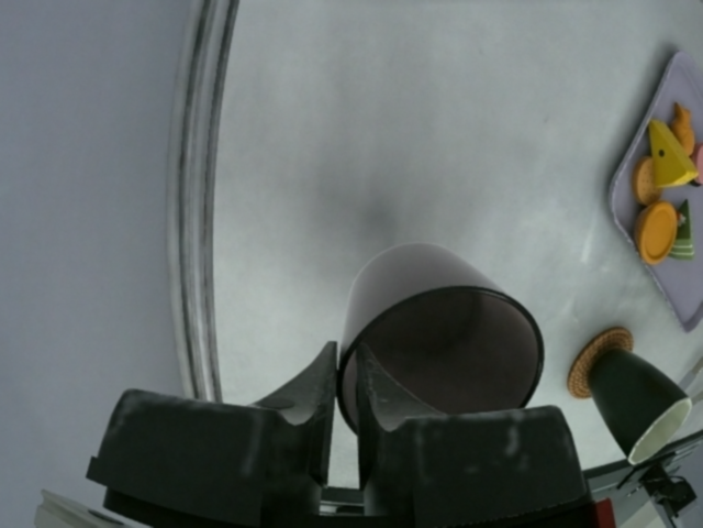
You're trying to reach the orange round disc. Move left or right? Right
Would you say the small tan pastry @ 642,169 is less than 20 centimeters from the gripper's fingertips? No
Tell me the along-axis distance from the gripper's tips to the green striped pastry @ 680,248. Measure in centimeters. 9.3 centimeters
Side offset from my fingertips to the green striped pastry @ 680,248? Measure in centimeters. Right 33.5 centimeters
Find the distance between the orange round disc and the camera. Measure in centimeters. 21.6 centimeters
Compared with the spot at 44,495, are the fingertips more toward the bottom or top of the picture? Top
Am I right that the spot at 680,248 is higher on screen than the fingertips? Yes
